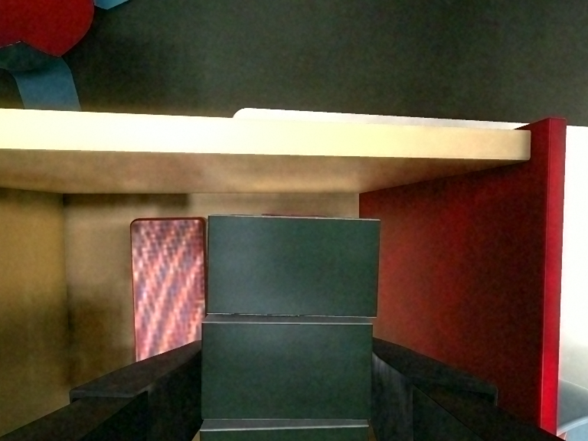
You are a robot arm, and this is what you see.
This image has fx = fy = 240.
Of the two, the point at (405, 214) and the point at (58, 66), which one is farther back? Answer: point at (58, 66)
Check whether the distance from the camera to the point at (66, 331) is below 6cm. Answer: no
Give the 3D distance separating the point at (58, 66) and the point at (482, 127). Measure in cm. Just the number. Answer: 22.6
Checking: how far is the point at (306, 20) from my camera right now? Measure in cm. Just the number. Answer: 13.3
